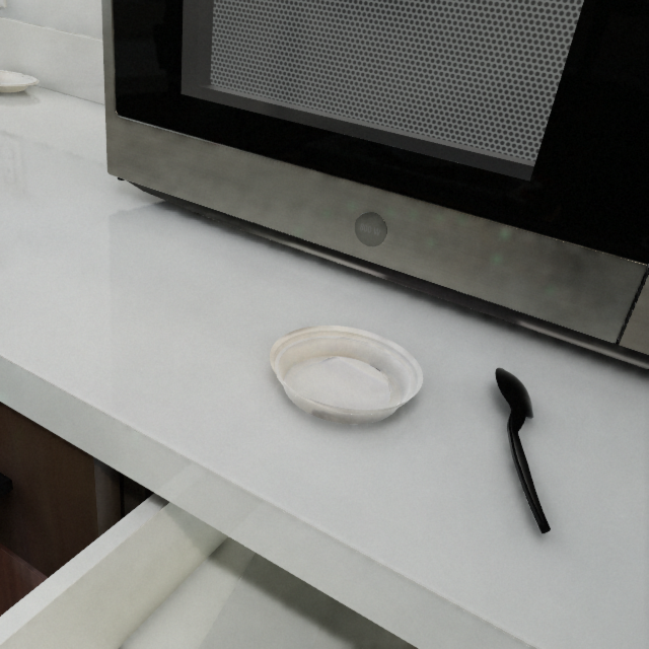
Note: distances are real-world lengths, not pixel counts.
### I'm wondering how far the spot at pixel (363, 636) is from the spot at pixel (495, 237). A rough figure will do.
Roughly 0.29 metres

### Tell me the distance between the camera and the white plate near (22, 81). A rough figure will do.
Roughly 1.08 metres

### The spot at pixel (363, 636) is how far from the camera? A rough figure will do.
Roughly 0.39 metres

